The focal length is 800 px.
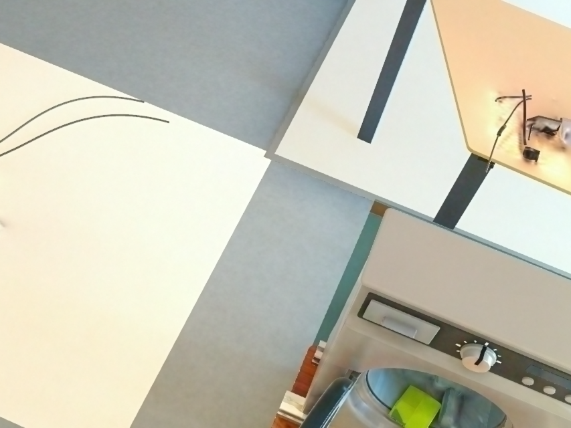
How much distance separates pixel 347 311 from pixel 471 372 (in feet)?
0.68

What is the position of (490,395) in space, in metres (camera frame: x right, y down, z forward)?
(0.299, 0.265, 1.167)

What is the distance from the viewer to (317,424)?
1111 millimetres

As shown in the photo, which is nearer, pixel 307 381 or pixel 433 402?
pixel 433 402

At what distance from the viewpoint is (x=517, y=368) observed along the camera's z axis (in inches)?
43.90

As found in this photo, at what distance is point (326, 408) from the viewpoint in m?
1.13

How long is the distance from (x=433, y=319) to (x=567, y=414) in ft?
0.81

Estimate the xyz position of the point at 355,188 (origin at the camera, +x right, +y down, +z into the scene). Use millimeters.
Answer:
(242, -89, 2771)

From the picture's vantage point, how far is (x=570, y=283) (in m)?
1.15

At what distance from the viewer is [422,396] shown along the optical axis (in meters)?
1.40

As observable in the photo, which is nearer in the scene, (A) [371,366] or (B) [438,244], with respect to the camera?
(B) [438,244]

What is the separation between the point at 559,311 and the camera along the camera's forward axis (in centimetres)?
111.9

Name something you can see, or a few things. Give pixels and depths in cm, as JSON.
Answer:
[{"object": "round washing machine door", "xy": [312, 420], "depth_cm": 111.6}, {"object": "washing machine dial", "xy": [476, 360], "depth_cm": 110.1}, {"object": "washing machine soap drawer", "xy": [406, 321], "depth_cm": 111.7}, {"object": "light green cloth", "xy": [406, 414], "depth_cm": 138.4}]

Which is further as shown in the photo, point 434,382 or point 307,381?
point 307,381

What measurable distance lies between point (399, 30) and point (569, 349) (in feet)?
5.22

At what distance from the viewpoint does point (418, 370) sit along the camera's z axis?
1.19m

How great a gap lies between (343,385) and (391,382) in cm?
26.0

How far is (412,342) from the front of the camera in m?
1.16
